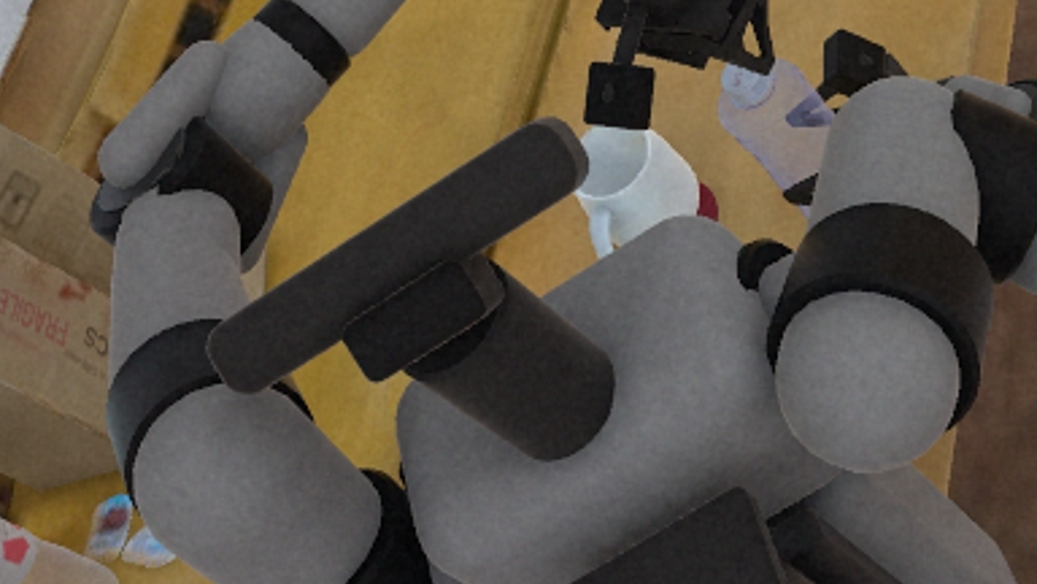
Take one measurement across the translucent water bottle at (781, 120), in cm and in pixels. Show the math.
Physical size ≈ 6.7 cm
Edge pixels: (745, 150), (817, 93)
Size in the image = √((817 - 745)² + (150 - 93)²) = 92 px
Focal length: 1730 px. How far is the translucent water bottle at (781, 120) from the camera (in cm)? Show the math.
Depth = focal length × physical size / size in the image = 1730 × 6.7 / 92 = 126.0 cm
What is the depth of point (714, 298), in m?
0.79
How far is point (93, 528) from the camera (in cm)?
159.2
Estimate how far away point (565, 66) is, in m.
1.70
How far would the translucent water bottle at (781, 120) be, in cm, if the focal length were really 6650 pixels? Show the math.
Depth = focal length × physical size / size in the image = 6650 × 6.7 / 92 = 484.3 cm
